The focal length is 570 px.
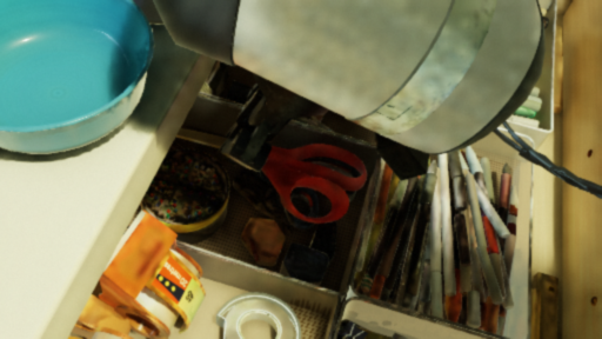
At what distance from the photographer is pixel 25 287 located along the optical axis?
272mm

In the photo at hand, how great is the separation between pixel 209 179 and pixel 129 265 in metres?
0.14

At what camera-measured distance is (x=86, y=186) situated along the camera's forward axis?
0.31m

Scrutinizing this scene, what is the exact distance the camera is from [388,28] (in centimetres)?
22.1

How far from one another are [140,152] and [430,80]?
17.2 centimetres

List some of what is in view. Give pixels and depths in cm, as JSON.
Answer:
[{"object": "small brown block", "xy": [255, 230], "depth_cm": 52.2}, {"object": "red handled scissors", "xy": [282, 164], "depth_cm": 51.6}, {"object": "orange packaging", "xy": [138, 273], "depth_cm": 40.3}]

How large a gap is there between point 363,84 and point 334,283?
30.4cm

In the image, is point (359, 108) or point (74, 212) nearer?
point (359, 108)

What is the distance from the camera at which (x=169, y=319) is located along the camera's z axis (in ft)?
1.43

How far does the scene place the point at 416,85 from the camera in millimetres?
234

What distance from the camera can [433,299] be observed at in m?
0.48

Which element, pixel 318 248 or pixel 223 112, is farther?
pixel 223 112

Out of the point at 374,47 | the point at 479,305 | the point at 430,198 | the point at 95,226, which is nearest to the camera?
the point at 374,47

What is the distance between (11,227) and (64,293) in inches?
1.84

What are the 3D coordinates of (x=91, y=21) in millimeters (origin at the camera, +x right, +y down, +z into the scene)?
(-129, -91, 354)

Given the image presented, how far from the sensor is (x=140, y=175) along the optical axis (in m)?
0.33

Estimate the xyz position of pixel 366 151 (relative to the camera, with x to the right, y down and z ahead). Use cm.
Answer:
(6.2, -1.7, 54.8)

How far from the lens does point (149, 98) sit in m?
0.35
